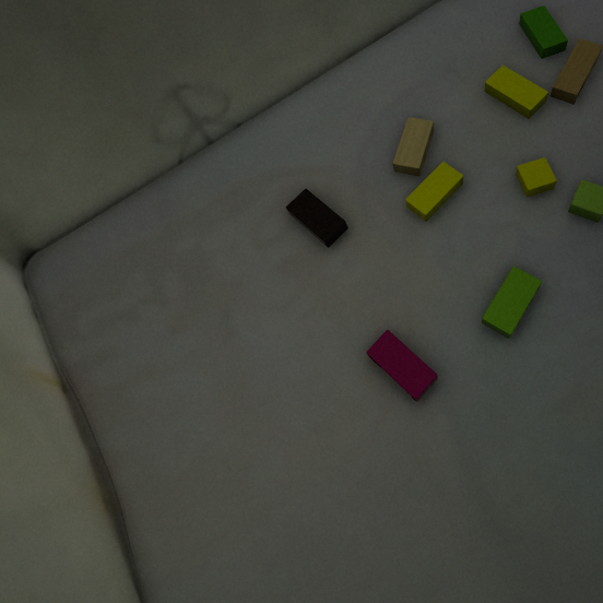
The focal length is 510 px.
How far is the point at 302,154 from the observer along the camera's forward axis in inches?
20.74

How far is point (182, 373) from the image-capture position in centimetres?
49.0

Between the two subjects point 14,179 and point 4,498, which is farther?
point 14,179

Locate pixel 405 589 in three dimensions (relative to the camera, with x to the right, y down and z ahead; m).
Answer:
(0.079, 0.204, 0.389)

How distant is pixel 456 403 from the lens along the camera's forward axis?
414 mm

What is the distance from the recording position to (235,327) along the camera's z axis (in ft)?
1.603

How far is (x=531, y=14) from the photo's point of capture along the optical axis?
0.485 metres

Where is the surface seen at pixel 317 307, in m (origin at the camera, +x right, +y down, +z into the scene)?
(0.018, 0.003, 0.472)

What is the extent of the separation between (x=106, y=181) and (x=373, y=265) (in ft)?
0.944

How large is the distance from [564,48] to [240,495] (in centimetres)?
52.5

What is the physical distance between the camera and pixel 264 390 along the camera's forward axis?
0.463m

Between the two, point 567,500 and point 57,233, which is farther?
point 57,233

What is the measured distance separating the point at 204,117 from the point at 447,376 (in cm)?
35.3

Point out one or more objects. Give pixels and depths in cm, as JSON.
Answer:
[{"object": "magenta block", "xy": [420, 374], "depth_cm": 41.3}, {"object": "dark brown block", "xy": [309, 212], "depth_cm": 48.6}, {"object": "long light green block", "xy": [507, 304], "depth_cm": 40.9}]

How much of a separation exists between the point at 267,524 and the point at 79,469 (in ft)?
0.516

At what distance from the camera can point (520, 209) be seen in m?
0.443

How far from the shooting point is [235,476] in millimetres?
449

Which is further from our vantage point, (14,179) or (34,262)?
(34,262)
